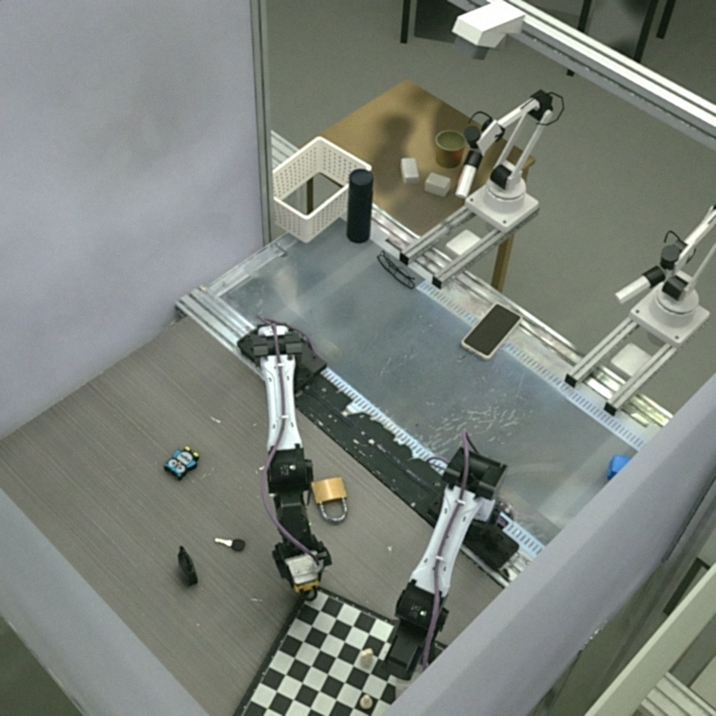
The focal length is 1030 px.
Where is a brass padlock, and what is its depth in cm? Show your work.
Pixel: (336, 493)
Edge pixels: (316, 504), (346, 496)
Span in pixels = sqrt((346 - 316)^2 + (504 - 496)^2) = 31 px
True span: about 6.5 cm
Distance from the camera = focal length * true span / span in pixels = 1030 * 6.5 / 31 = 216.0 cm
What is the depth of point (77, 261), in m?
2.177
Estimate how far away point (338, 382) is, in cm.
238.4
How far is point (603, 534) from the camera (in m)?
1.350
